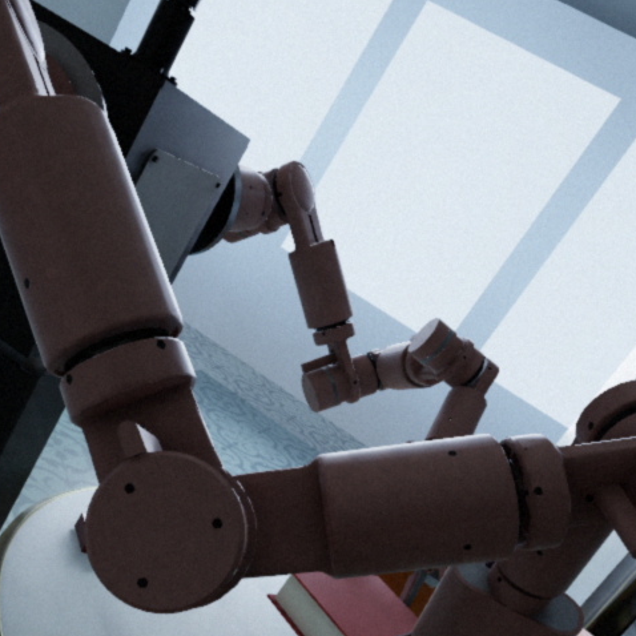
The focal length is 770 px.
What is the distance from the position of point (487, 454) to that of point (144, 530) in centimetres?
18.9

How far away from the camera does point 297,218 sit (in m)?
1.193

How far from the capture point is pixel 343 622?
69.3cm

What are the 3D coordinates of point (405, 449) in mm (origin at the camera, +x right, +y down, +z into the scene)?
(45, 70, 413)

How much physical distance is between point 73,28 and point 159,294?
1.402 feet

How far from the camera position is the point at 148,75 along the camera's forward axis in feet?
2.239

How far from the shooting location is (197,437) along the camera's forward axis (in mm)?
360

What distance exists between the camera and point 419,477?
15.52 inches

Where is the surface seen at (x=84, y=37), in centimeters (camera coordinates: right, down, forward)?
(-20.4, -23.9, 69.1)

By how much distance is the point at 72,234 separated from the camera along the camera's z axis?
35.3 cm

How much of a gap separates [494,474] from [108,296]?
0.681 ft

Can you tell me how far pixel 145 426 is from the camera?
0.357 metres

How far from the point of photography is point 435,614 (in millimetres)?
539

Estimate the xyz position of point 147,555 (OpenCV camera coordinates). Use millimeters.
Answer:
(-67, 94, 290)

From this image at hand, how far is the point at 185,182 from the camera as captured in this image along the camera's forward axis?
2.740 feet
